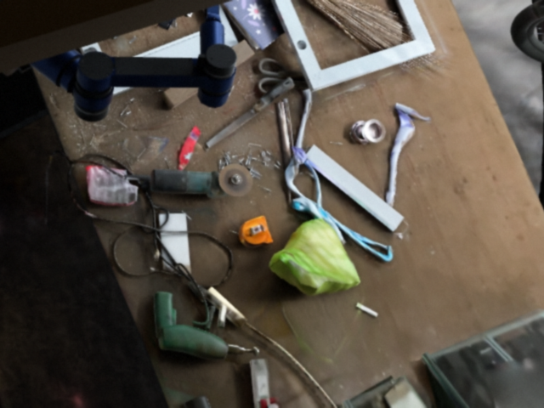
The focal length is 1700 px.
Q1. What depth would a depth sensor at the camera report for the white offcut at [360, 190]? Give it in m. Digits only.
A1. 4.61

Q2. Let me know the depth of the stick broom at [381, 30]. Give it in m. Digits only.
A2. 4.75

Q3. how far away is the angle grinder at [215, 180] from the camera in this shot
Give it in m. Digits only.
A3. 4.45

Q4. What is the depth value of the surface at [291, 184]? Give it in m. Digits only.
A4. 4.56

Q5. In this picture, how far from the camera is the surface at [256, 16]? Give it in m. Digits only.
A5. 4.64

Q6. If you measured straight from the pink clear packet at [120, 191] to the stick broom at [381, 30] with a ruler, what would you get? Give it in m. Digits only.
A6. 0.90

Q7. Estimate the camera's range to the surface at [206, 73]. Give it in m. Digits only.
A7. 3.92

